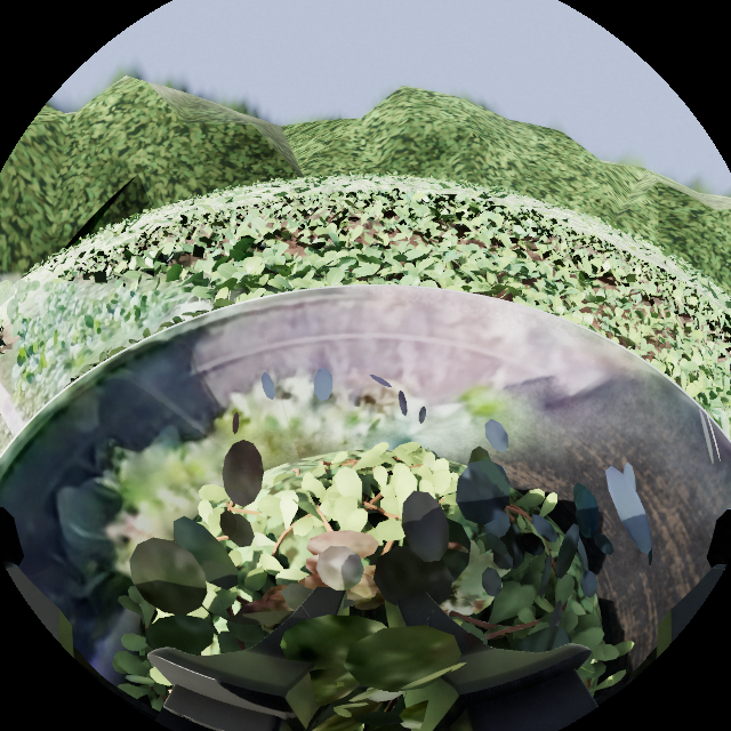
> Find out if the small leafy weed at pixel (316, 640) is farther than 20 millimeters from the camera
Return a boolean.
True
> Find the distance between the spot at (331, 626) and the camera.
36 millimeters
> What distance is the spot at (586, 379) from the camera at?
125 millimeters
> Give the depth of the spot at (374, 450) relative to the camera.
179 millimeters
